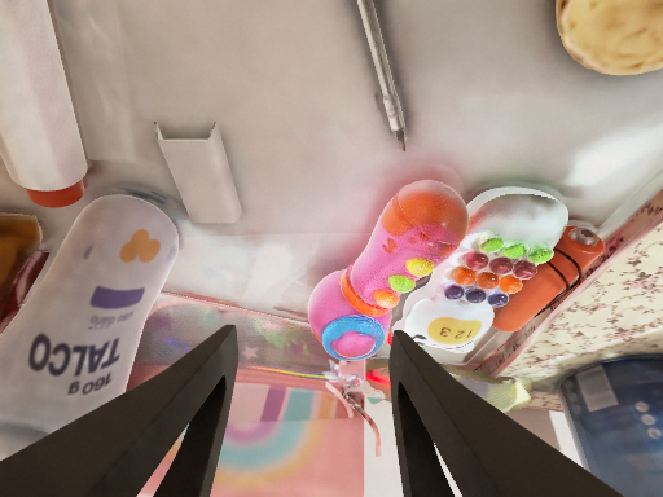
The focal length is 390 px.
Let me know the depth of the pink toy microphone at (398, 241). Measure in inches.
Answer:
9
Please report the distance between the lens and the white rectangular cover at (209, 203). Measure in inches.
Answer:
10
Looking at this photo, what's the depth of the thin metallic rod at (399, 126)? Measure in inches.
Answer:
8
